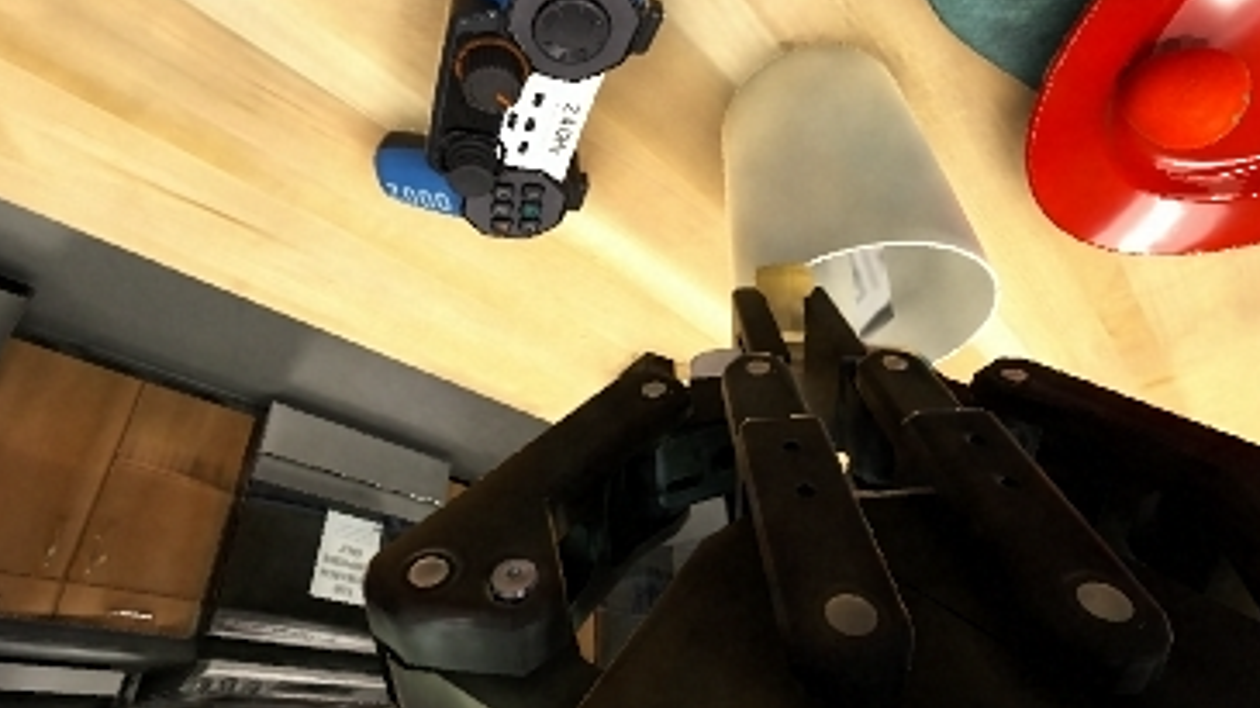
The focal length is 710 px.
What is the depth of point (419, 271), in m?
0.409
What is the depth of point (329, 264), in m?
0.399
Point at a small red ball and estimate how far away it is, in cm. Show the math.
Location: (1158, 108)
Endpoints: (1184, 48), (1184, 148)
Span in pixels = 148 − 48 = 100 px
True span ≈ 4.0 cm
Distance = focal length × true span ÷ span in pixels = 710 × 4.0 ÷ 100 = 28.4 cm
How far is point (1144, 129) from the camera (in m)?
0.304
